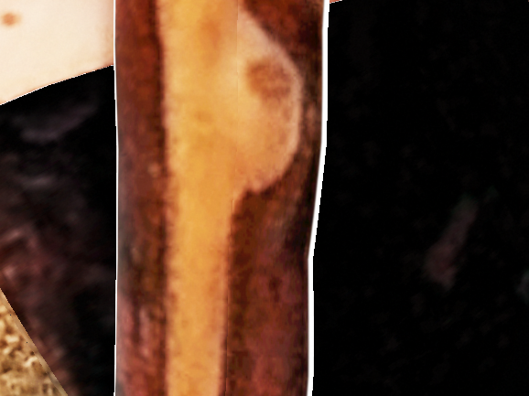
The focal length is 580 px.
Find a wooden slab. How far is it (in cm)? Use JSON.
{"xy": [201, 137], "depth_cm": 17.8}
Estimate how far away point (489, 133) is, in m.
0.22
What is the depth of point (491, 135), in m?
0.22
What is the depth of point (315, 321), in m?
0.20
